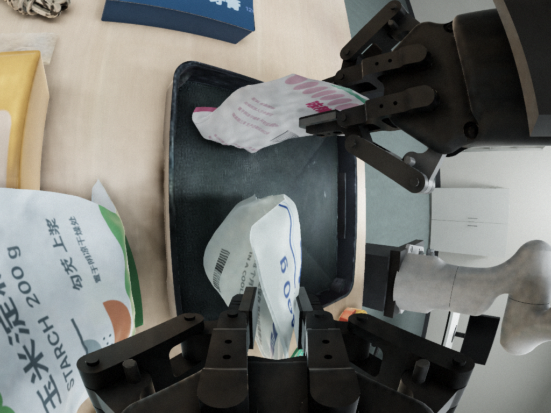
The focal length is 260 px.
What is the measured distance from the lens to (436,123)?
11.3cm

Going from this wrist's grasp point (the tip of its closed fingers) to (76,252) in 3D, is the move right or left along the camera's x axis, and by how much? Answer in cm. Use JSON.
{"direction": "left", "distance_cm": 11.7}

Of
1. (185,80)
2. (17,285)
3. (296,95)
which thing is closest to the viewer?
(17,285)

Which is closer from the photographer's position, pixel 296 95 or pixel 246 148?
pixel 296 95

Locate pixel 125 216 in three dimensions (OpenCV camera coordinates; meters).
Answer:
(-0.133, 0.009, 0.202)

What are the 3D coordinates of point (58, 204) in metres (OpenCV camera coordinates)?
(-0.128, -0.001, 0.115)

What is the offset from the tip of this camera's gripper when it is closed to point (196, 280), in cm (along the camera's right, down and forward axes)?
(-8.0, 1.6, 10.0)

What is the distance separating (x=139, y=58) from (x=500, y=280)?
2.242 ft

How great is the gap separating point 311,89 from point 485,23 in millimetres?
108

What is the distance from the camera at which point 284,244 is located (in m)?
0.111

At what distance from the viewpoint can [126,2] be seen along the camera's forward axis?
0.149 meters

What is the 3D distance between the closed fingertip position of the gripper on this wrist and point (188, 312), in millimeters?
138

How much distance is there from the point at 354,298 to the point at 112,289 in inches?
16.77

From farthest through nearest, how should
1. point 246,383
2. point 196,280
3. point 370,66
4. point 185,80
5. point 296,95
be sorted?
point 196,280
point 185,80
point 296,95
point 370,66
point 246,383

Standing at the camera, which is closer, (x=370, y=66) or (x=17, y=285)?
(x=17, y=285)

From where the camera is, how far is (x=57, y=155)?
15.7 centimetres

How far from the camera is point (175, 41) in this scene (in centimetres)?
21.8

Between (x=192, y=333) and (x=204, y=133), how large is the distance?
17.0 cm

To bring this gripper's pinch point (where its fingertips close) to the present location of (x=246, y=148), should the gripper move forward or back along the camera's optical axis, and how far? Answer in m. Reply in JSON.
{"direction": "forward", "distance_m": 0.098}

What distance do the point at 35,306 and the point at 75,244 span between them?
46mm

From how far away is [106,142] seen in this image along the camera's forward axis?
0.612 ft

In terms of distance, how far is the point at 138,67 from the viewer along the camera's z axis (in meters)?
0.197

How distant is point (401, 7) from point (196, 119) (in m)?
0.185

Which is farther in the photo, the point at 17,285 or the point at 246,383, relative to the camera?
the point at 17,285

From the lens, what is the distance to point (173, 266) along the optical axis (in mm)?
197

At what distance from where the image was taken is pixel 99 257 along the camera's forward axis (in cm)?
13.4

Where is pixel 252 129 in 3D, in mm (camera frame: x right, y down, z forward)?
(-19, -64, 206)
